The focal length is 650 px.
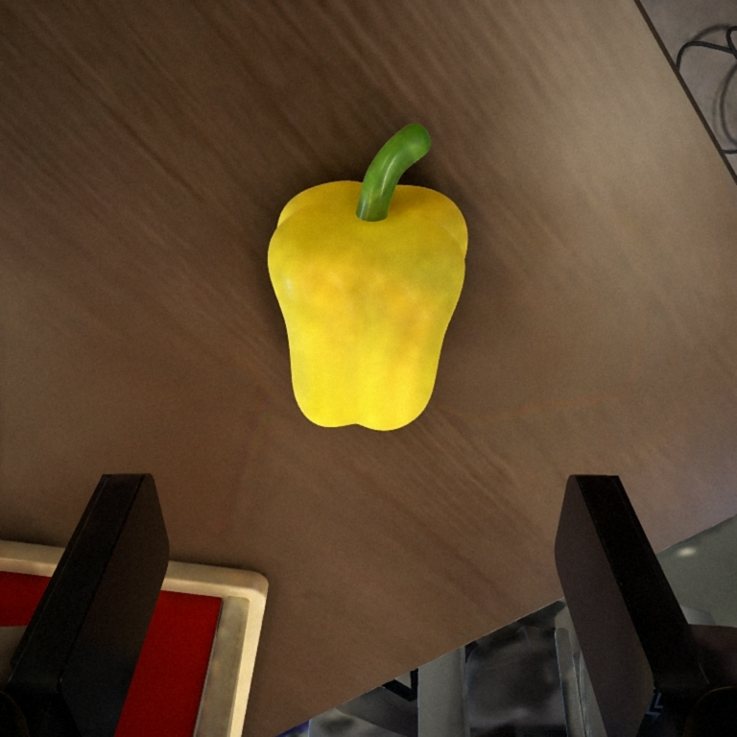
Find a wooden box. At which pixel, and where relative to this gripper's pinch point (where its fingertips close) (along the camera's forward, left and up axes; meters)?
(224,675), offset (0.101, 0.047, -0.082)

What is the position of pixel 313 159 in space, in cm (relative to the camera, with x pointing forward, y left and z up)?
(16.5, 1.4, 5.2)

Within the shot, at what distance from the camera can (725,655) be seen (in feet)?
0.266

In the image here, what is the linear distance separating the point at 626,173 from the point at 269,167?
0.091 meters

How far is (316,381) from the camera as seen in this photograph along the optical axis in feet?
0.512

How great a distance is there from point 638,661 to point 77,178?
162mm

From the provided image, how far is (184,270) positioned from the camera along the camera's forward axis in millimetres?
181

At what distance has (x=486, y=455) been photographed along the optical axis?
0.719 feet

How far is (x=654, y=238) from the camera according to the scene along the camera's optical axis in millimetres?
176

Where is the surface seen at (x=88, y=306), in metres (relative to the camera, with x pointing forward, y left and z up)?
(0.188, 0.080, 0.018)

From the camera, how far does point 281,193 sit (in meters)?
0.169

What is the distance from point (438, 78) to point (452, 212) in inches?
1.28

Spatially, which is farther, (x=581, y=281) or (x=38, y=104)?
(x=581, y=281)

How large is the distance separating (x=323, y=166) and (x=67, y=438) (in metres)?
0.125

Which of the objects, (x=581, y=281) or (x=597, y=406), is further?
(x=597, y=406)

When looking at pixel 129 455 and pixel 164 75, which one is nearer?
pixel 164 75

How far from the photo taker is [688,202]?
17.1cm

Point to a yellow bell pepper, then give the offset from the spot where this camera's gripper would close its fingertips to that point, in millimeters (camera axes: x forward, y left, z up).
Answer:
(346, 282), offset (18, 3, 38)

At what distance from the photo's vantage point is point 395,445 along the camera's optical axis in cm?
21.7
